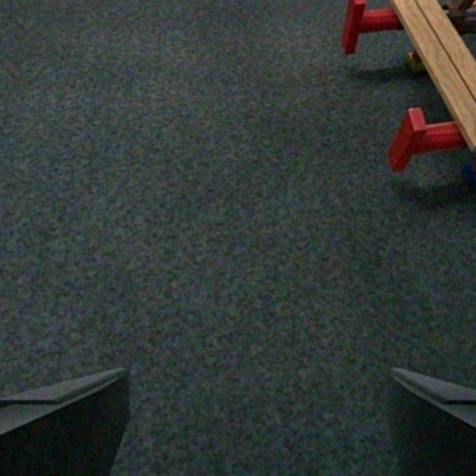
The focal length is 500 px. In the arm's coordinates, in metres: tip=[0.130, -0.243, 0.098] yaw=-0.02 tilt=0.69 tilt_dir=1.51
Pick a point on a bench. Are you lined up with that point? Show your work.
Bench: at (441, 54)
Spot straight below the gripper: below the picture
Error right in the picture ≈ 0.111 m
Error up in the picture ≈ 0.242 m
Picture right, in the arm's axes = (cos(yaw), sin(yaw)) = (cos(-0.02), sin(-0.02)) = (1.000, -0.020)
Picture up, in the arm's axes = (-sin(yaw), cos(yaw)) = (0.020, 1.000)
Move = error right * picture right + error up * picture up = 0.111 * (1.000, -0.020) + 0.242 * (0.020, 1.000) = (0.116, 0.240) m
Goal = tip + move = (0.130, -0.243) + (0.116, 0.240) = (0.246, -0.003) m
Length of the move = sqrt(0.116^2 + 0.240^2) = 0.267 m
Lined up (within 0.02 m)? 0.267 >= 0.02, so no
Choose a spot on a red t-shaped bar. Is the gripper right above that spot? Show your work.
Red t-shaped bar: at (378, 22)
Spot straight below the gripper: below the picture
Error right in the picture ≈ 0.079 m
Error up in the picture ≈ 0.294 m
Picture right, in the arm's axes = (cos(yaw), sin(yaw)) = (cos(-0.02), sin(-0.02)) = (1.000, -0.020)
Picture up, in the arm's axes = (-sin(yaw), cos(yaw)) = (0.020, 1.000)
Move = error right * picture right + error up * picture up = 0.079 * (1.000, -0.020) + 0.294 * (0.020, 1.000) = (0.085, 0.292) m
Goal = tip + move = (0.130, -0.243) + (0.085, 0.292) = (0.215, 0.049) m
Length of the move = sqrt(0.085^2 + 0.292^2) = 0.304 m
Lined up (within 0.02 m)? 0.304 >= 0.02, so no
